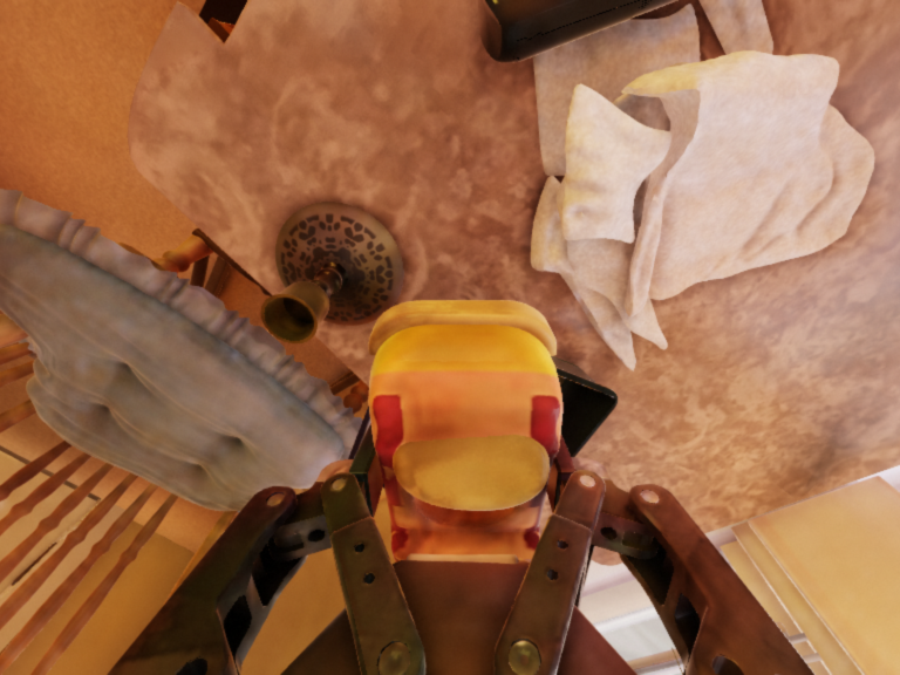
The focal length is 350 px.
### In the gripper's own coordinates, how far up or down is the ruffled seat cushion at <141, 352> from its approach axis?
Down: 6.1 cm

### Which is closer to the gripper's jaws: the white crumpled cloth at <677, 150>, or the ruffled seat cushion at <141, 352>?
The white crumpled cloth

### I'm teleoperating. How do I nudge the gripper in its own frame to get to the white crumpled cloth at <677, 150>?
Right: 10.3 cm / up: 12.3 cm / forward: 4.7 cm

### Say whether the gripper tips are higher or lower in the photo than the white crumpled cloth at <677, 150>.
Lower

